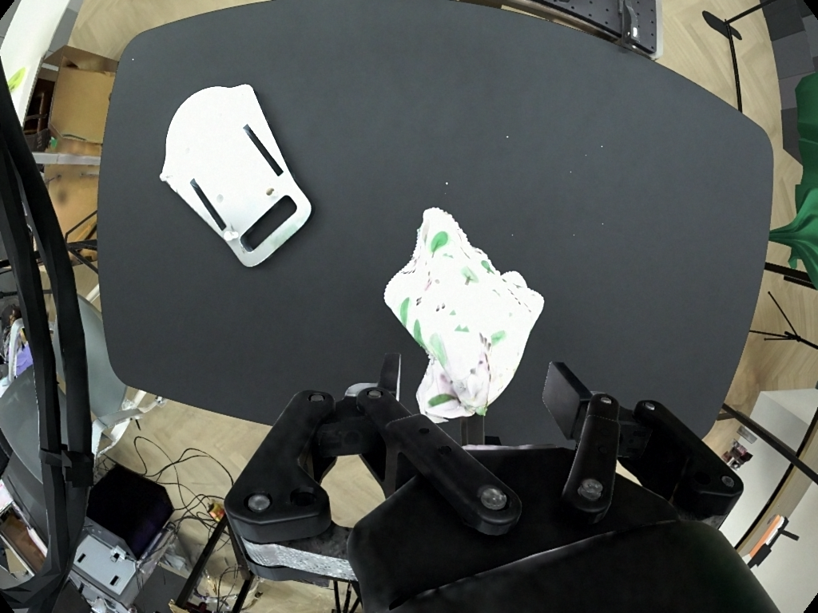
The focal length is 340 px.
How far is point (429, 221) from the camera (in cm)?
22.9
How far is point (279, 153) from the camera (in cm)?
39.5
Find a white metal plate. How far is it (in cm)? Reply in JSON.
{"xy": [241, 165], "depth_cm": 39.8}
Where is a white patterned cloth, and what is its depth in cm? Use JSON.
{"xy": [442, 277], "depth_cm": 19.0}
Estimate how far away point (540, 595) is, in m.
0.027
